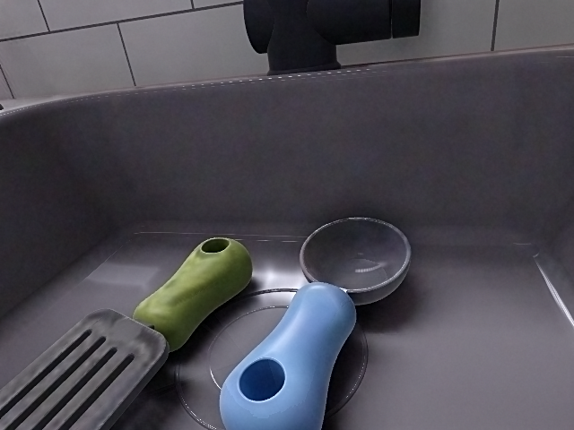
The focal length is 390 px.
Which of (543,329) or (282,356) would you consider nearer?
(282,356)

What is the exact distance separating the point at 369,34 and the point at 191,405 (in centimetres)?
14.6

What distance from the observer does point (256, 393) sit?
89 millimetres

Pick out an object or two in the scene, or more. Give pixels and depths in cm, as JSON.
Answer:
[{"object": "black cylinder", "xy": [410, 13], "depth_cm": 14.6}, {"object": "green handled grey spatula", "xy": [122, 354], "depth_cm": 10.0}, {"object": "blue handled spoon", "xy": [318, 321], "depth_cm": 9.5}]

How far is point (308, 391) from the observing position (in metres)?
0.08

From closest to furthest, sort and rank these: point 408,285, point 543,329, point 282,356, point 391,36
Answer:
point 282,356 < point 543,329 < point 408,285 < point 391,36

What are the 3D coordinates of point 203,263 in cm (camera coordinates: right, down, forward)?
(-2.8, 1.6, 12.8)

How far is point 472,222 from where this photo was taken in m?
0.15

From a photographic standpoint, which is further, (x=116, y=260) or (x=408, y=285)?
(x=116, y=260)

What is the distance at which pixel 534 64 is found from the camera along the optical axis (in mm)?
125

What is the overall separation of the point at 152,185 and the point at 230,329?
92mm

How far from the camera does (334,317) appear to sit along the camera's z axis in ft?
0.32

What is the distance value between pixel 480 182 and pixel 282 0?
0.340ft

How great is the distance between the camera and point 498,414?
0.09 m

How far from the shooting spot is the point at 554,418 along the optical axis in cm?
8.7

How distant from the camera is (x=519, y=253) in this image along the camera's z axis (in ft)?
0.47

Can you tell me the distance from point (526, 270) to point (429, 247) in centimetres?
3.3

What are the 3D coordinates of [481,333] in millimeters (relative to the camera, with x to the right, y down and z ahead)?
(56, 34, 112)
